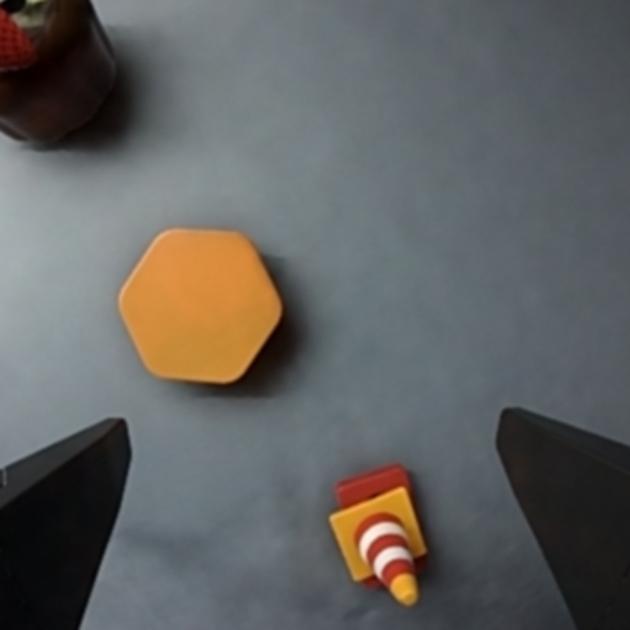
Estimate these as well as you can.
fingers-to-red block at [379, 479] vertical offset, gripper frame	4.0 centimetres down
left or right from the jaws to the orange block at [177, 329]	Left
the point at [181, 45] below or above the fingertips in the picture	Above
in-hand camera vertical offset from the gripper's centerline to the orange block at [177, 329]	1.2 centimetres up
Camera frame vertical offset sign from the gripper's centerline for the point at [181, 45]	Up
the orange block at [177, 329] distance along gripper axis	4.7 centimetres
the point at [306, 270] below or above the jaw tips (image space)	Above
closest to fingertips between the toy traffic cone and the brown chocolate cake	The toy traffic cone
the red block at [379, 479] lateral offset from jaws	2.6 centimetres right
